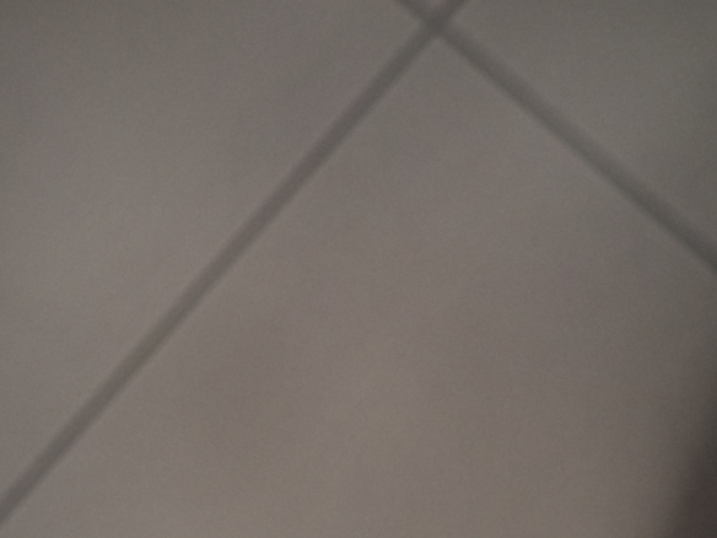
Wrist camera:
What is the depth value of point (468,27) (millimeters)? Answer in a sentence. Relative to the camera, point (468,27) sits at a depth of 1019 millimeters.
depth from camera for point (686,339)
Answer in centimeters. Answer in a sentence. The camera is separated from point (686,339) by 99.8 centimeters.
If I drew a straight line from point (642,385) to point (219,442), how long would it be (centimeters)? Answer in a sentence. The distance of point (642,385) from point (219,442) is about 22.5 centimeters.
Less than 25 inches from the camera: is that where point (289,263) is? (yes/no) No.
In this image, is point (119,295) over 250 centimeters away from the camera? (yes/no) No.
